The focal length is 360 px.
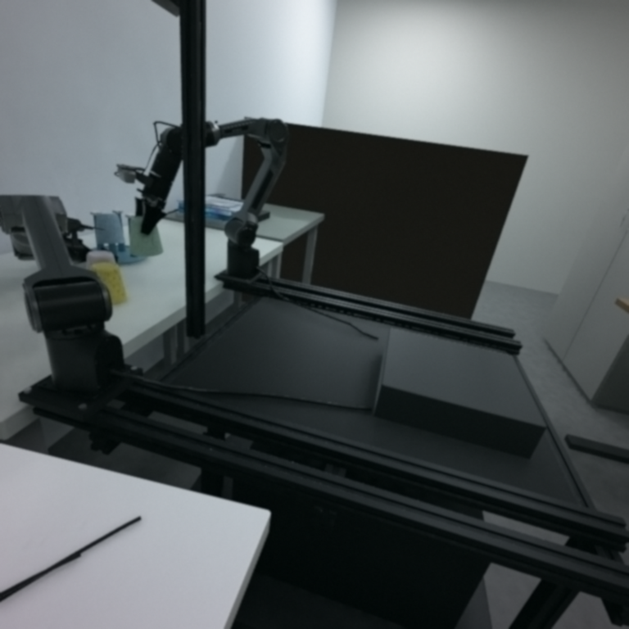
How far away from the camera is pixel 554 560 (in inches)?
16.16

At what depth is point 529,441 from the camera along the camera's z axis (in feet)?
1.876

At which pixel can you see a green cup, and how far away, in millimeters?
(145,247), 882 millimeters

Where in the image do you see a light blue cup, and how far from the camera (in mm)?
(113,223), 1036 mm

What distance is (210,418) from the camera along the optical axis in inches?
22.14

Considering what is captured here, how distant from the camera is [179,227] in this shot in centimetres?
156.9

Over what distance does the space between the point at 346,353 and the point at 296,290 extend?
0.352 meters

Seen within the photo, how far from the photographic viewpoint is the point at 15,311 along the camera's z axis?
760 mm

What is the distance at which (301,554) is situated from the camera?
2.492 ft

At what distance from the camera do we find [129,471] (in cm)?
130.6

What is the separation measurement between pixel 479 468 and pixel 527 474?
0.076 meters

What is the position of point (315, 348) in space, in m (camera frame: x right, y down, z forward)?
(0.003, 0.077, 0.816)

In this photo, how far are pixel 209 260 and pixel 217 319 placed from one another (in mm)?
1289

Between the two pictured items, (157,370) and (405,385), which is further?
(157,370)

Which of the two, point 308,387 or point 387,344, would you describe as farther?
point 387,344

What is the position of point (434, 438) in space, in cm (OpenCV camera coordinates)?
(20.0, 20.7, 60.1)

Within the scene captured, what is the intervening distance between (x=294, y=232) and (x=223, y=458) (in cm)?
136.3

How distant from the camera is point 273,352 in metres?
0.777

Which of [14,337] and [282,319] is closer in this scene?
[14,337]
